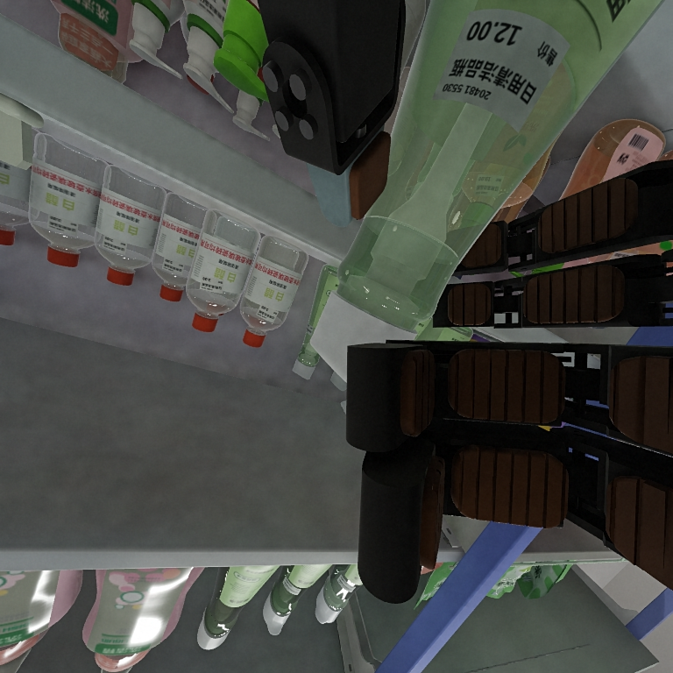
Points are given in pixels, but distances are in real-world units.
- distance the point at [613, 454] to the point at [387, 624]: 73 centimeters
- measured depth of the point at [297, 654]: 41 centimeters
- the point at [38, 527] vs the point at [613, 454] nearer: the point at [613, 454]
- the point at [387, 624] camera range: 50 centimeters
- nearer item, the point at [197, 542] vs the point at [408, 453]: the point at [408, 453]
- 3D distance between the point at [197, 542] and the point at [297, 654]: 42 centimeters
